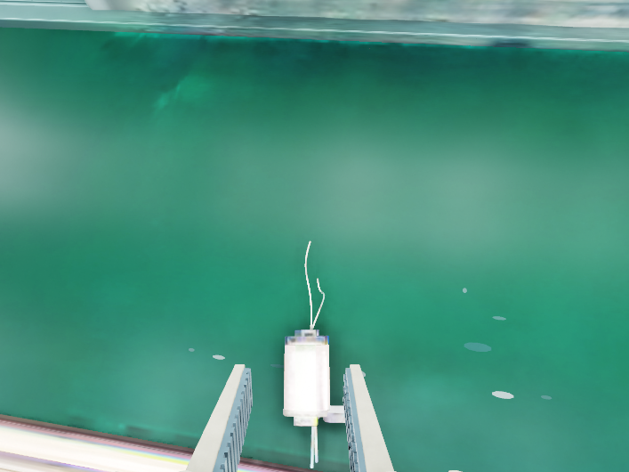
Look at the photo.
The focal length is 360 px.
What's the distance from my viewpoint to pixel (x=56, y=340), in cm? 23.1 cm
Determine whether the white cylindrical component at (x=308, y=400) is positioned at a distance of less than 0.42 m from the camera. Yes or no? yes
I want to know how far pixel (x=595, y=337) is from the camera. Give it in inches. 8.1 in
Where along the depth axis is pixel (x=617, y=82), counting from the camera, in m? 0.243 m
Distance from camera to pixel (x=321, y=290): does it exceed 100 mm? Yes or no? yes
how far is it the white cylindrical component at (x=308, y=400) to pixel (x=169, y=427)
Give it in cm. 8.9 cm
